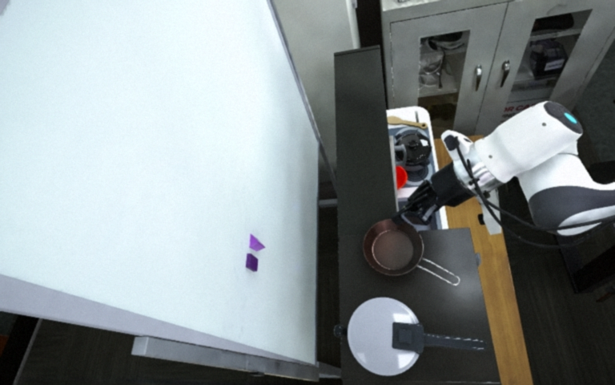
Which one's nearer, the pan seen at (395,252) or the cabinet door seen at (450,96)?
Going with the pan.
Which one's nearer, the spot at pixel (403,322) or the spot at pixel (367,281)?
Going with the spot at pixel (403,322).
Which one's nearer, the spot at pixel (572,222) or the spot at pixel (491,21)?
Going with the spot at pixel (572,222).
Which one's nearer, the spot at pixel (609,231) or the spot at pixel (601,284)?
Going with the spot at pixel (601,284).
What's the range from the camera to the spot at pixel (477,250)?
Estimated at 1.63 m.
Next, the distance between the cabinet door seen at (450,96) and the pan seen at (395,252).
Around 1.31 m, point to point.
